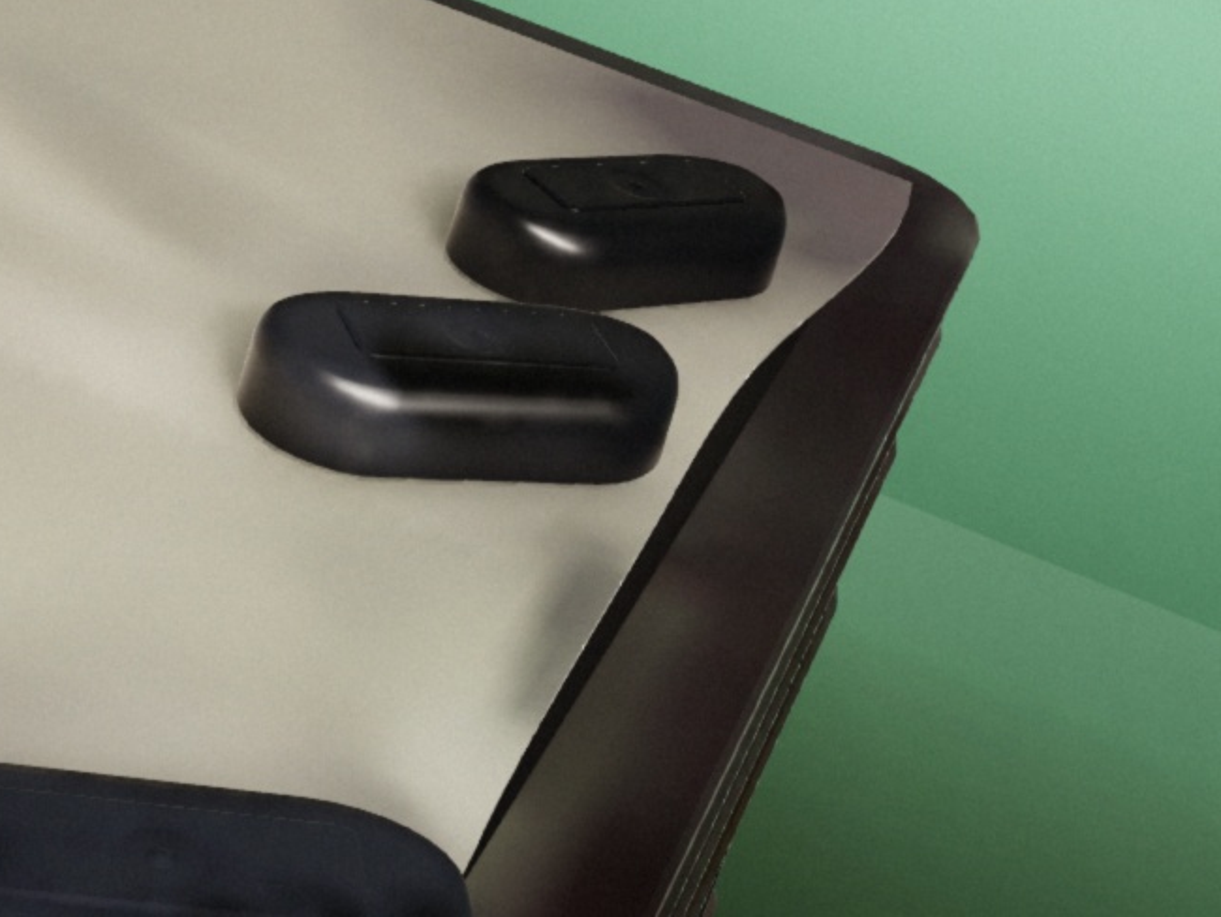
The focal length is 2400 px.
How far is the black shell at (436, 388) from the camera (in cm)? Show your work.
Actual size: about 5.5 cm
Edge pixels: (240, 375), (676, 405)
Size in pixels = sqrt((676 - 240)^2 + (405 - 375)^2) = 437 px
Distance = focal length * actual size / size in pixels = 2400 * 5.5 / 437 = 30.2 cm
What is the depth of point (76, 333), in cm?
30.3
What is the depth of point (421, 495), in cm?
29.1
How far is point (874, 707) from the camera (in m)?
1.29
